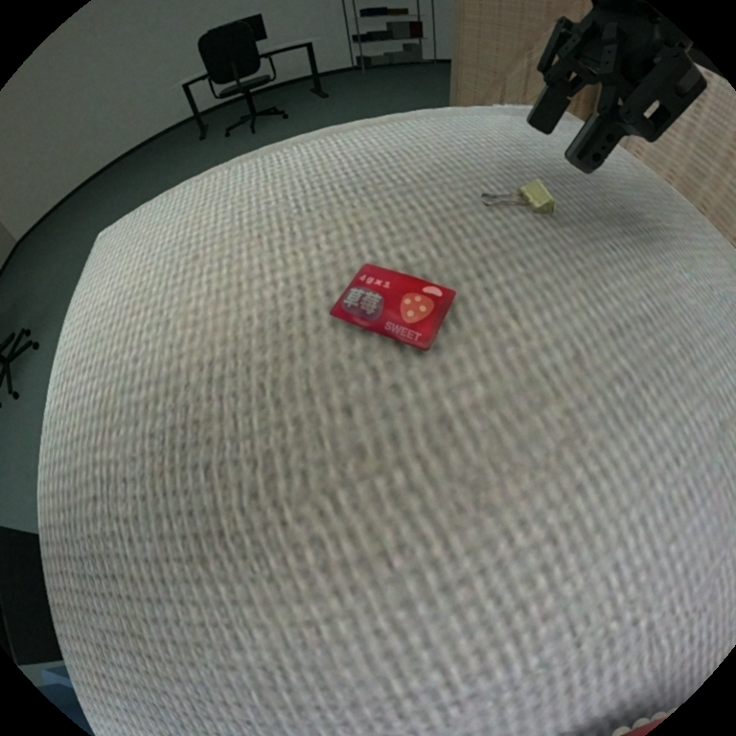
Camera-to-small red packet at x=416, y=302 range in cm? 15.1 centimeters.
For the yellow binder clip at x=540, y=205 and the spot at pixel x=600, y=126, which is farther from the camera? The yellow binder clip at x=540, y=205.
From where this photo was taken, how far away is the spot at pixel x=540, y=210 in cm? 19.6 centimeters.
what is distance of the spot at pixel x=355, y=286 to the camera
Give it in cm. 16.5 centimeters.
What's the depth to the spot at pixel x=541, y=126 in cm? 16.4 centimeters.
